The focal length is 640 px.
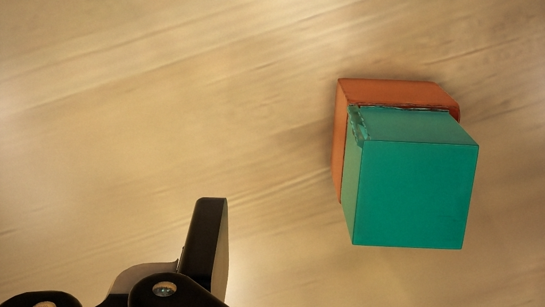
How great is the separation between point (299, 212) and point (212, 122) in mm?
69

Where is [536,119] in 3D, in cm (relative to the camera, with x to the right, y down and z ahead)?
(13.8, -1.8, 33.7)

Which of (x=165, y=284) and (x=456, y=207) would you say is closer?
(x=165, y=284)

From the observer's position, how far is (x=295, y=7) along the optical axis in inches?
12.49

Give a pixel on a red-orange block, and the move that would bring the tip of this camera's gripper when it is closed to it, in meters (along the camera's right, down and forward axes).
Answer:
(373, 91), offset (0.015, -0.043, 0.135)

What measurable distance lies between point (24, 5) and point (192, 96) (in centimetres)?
9.3

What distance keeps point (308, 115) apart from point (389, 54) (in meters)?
0.052

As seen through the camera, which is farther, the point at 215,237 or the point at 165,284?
the point at 215,237

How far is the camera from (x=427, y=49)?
1.066 ft

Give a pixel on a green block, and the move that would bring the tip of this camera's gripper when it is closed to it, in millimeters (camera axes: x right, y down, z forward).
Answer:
(380, 199), offset (10, 3, 81)

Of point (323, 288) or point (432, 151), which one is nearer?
point (432, 151)

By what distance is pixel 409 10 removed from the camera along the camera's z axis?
31.8 centimetres

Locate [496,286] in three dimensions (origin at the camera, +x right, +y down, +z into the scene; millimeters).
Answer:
(129, 76, 370)

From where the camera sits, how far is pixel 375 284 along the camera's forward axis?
369mm

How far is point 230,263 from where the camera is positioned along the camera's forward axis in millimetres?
364

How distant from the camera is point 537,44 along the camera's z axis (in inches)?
12.77

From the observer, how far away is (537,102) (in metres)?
0.334

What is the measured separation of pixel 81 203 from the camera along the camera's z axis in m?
0.351

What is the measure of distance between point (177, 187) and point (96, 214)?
1.88 inches
